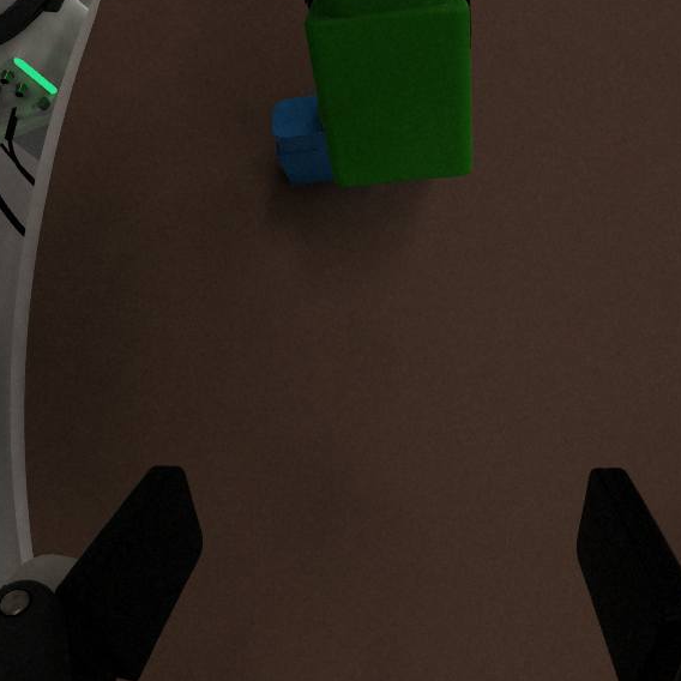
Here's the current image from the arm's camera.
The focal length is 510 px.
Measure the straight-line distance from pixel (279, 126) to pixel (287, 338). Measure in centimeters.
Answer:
Close to 12.2 centimeters.
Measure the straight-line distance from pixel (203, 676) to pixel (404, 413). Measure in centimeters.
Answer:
Close to 22.1 centimeters.
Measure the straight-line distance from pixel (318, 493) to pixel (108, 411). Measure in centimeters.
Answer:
Close to 15.0 centimeters.
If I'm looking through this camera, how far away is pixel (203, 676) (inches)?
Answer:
The camera is 11.0 inches from pixel (203, 676).
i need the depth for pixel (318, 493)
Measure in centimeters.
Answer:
That's 28.6 centimeters.
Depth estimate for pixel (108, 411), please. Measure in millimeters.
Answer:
That's 316 millimeters.
